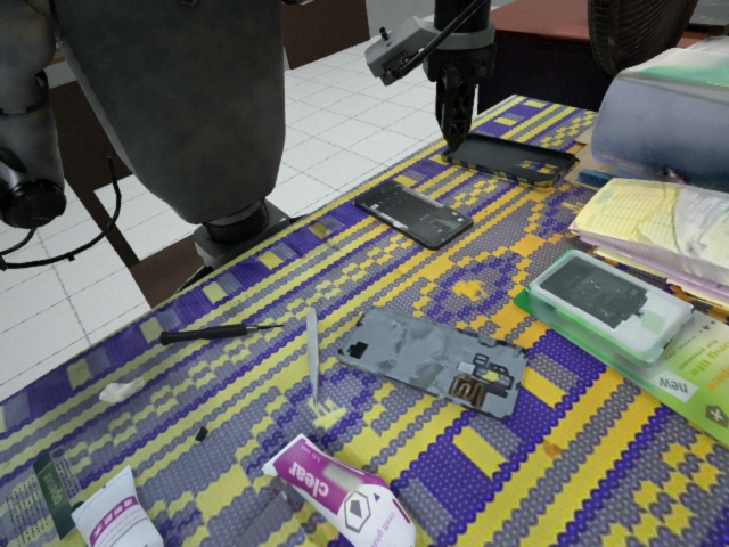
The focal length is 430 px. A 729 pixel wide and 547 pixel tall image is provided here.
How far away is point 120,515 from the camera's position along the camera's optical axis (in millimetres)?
312

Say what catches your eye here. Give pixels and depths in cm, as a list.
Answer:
- clear plastic packet (50, 503): 33.6 cm
- gray phone cover (382, 349): 40.1 cm
- black rectangular slab (440, 227): 51.4 cm
- battery package (685, 364): 34.3 cm
- black phone case (489, 154): 63.6 cm

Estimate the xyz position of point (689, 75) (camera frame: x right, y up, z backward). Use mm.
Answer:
(345, 209, -451)

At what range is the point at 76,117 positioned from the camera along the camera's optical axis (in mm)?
903

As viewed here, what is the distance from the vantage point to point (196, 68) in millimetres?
396

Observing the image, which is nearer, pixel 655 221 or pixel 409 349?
pixel 409 349

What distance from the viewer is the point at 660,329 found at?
1.182ft

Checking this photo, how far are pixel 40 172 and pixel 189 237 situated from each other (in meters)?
0.760

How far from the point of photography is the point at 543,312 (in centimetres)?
40.2

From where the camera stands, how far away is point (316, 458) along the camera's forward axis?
0.321m

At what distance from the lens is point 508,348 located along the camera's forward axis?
0.381m

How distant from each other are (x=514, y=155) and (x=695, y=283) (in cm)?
30.5

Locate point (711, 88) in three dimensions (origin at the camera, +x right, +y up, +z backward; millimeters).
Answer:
(341, 182, -418)

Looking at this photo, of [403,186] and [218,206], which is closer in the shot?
[218,206]

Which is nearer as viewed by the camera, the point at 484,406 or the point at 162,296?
the point at 484,406

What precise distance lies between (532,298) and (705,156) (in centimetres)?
23.3

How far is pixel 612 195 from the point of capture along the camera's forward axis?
0.479 meters

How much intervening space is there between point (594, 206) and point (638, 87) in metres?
0.132
